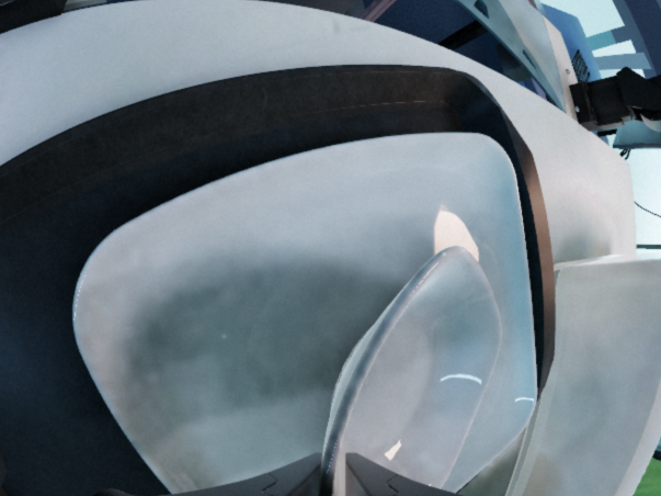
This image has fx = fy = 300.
Depth to the white dish near (452, 335), please. [inches] Just the number.
=> 5.9
What is the distance between the camera and the surface at (368, 102)? [inches] Just the number.
=> 5.8
whether the surface at (492, 379) is farther from the viewer than the surface at (418, 139)
Reply YES or NO.
=> YES
the depth at the surface at (428, 347)? [inches] Just the number.
=> 5.8
What's the camera's distance to the surface at (275, 68)? [inches] Just the number.
=> 5.1
How far away does the surface at (409, 11) sit from the point where this was shot? [inches] Just the number.
=> 44.5
At what distance from the camera does the surface at (226, 124) appear? [inches] Just the number.
=> 4.6
Could you tell me how far apart the white dish near (452, 335) and the surface at (226, 124) really are? [inches] Just the number.
=> 6.0
